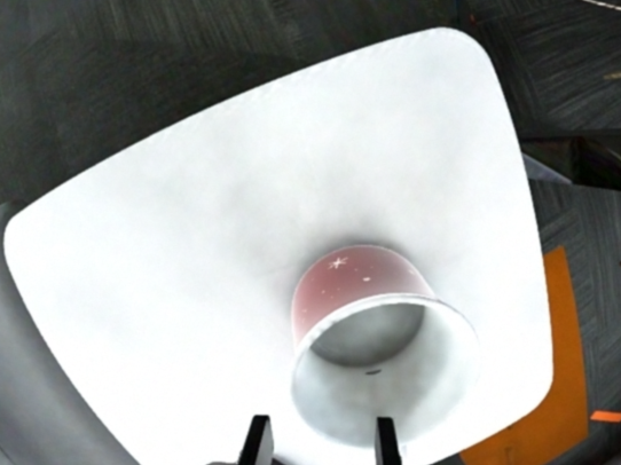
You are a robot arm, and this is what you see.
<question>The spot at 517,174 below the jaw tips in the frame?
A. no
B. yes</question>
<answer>A</answer>
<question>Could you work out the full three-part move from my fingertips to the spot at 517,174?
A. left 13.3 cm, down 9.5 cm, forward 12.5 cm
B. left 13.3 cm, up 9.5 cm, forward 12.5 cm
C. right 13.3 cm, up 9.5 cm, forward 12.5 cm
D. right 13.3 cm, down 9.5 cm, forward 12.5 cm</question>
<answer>C</answer>
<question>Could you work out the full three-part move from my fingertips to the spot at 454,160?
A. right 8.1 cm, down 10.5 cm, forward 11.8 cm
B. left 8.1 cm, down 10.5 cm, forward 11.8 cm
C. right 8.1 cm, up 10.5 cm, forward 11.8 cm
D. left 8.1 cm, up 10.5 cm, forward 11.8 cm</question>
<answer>C</answer>
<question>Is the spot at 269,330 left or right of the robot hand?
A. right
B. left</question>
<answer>B</answer>
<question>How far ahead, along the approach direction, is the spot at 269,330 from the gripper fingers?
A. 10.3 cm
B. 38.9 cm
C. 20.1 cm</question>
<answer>A</answer>
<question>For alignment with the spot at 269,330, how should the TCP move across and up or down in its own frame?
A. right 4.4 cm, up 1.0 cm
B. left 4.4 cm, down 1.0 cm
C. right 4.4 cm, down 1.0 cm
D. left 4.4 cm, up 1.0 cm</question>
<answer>B</answer>
